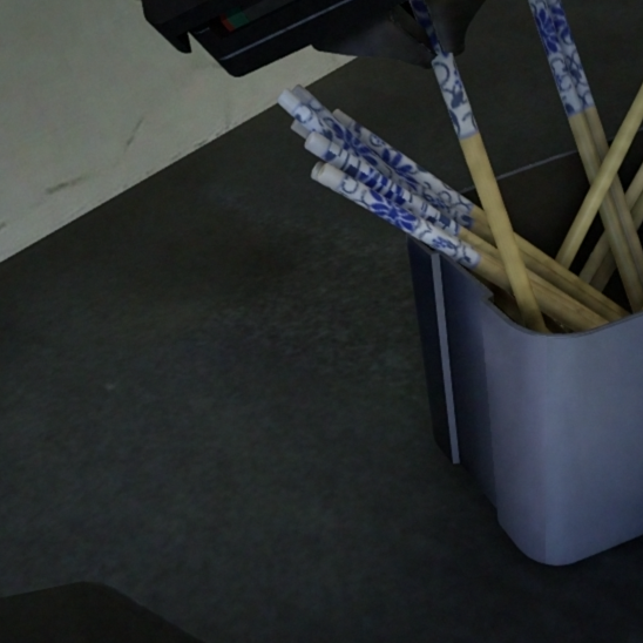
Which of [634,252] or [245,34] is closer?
[245,34]

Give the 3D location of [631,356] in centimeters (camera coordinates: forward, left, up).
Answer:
(26.6, -10.4, -1.2)

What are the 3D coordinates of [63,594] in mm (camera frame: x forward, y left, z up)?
(172, 58, -61)

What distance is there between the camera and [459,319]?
1.028 ft

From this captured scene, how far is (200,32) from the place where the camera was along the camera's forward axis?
173mm

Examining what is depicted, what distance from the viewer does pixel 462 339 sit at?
1.042 ft

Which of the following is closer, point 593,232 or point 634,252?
point 634,252

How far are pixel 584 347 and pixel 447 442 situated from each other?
0.422ft

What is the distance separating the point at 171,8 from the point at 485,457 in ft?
0.779

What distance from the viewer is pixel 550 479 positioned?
11.60 inches

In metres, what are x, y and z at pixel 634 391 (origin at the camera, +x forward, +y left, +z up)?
(0.277, -0.109, -0.024)

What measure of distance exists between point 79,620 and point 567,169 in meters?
0.287

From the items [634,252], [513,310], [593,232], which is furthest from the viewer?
[593,232]

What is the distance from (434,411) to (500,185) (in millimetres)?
107

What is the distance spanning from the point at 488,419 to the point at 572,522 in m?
0.051

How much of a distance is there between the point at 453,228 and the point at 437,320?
39 millimetres

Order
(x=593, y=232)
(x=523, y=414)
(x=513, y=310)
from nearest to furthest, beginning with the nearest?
1. (x=523, y=414)
2. (x=513, y=310)
3. (x=593, y=232)

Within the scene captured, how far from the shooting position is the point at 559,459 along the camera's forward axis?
0.287 meters

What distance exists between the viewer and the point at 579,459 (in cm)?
28.8

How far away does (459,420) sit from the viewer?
0.357 metres

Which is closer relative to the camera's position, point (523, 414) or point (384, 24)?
point (384, 24)

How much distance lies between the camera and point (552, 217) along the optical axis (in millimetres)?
371

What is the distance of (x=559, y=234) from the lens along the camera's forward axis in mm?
377
